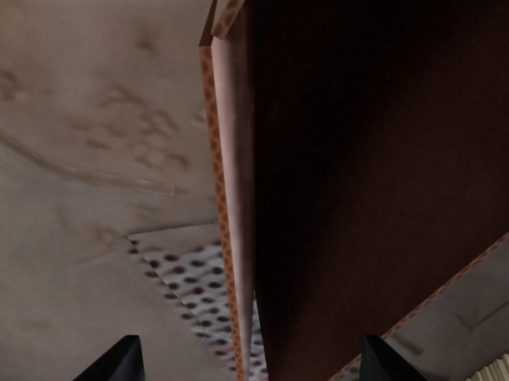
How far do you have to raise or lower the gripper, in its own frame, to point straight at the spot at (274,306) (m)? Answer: Down: 0.072 meters.
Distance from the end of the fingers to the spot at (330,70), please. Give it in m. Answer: Around 0.204 meters.
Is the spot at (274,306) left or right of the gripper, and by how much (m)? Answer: Right: 0.010 meters.
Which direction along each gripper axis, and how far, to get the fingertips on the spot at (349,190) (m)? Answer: Right: 0.040 meters, down: 0.013 meters, forward: 0.109 meters.
